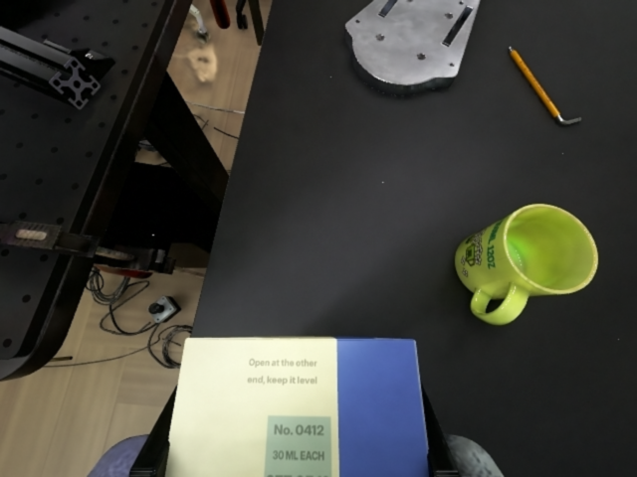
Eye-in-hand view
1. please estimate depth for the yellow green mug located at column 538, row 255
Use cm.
approx. 31.1 cm
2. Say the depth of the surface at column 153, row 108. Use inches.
approx. 14.8 in
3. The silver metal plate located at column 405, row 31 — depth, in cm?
approx. 42.4 cm
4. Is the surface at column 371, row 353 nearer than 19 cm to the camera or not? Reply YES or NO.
YES
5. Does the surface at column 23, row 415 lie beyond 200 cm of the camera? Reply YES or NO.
NO
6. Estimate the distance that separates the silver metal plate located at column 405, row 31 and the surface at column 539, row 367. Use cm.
approx. 49.7 cm
